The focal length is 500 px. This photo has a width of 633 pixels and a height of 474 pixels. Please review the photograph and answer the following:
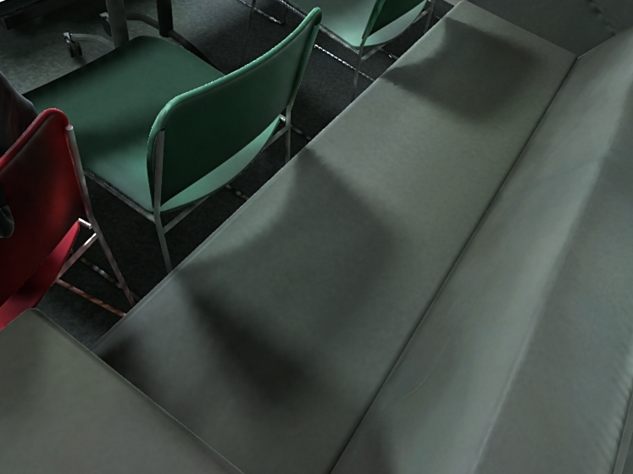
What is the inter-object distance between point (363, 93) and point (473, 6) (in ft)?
2.477

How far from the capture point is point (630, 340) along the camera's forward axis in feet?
2.603

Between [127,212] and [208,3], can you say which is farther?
[208,3]

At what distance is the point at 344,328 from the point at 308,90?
1.296 metres

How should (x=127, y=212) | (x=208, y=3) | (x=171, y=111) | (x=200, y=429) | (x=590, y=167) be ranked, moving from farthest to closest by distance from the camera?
1. (x=208, y=3)
2. (x=127, y=212)
3. (x=590, y=167)
4. (x=200, y=429)
5. (x=171, y=111)

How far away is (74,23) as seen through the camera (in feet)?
6.628

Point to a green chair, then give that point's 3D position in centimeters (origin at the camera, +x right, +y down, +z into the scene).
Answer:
[191, 115], at (-21.2, -20.6, 83.8)

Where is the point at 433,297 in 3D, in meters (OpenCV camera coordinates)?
(0.258, 0.134, 1.095)

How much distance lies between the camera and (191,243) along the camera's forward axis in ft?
4.991

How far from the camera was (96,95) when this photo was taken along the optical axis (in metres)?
1.158

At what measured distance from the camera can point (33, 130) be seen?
26.12 inches

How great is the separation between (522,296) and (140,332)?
699mm

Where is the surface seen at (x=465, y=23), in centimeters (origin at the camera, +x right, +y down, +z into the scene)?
(53.8, -77.3, 178.6)

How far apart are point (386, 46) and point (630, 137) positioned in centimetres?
142.2

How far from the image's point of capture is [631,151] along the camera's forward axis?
1087 millimetres

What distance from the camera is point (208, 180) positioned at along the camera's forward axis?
1123 mm

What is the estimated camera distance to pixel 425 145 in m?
1.373

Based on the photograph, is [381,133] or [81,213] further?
[381,133]
